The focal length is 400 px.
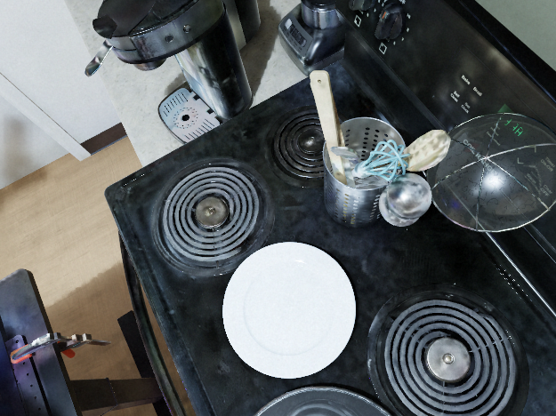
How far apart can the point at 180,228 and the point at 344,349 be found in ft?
1.203

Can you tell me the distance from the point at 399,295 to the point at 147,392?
1014mm

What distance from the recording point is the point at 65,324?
1685 millimetres

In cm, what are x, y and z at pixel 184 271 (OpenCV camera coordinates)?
(-17.1, 11.6, 74.0)

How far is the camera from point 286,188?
2.562 feet

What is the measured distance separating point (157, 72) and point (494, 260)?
836mm

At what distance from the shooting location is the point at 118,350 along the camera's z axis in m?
1.616

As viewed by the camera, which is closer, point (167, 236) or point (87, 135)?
point (167, 236)

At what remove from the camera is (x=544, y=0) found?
20.29 inches

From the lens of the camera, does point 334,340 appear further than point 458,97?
Yes

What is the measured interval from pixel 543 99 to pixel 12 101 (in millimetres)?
1734

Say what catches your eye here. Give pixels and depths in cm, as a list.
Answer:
- stove knob [386, 29]: 61.2 cm
- white plate [299, 318]: 68.1 cm
- coffee maker [205, 59]: 72.2 cm

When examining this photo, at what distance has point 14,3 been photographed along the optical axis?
129.4 centimetres

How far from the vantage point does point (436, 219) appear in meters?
0.721

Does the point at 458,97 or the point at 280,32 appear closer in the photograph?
the point at 458,97

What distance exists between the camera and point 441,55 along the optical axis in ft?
1.852

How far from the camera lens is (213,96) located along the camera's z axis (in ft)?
2.699

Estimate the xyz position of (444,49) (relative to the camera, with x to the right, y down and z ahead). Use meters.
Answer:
(0.228, -0.218, 0.557)
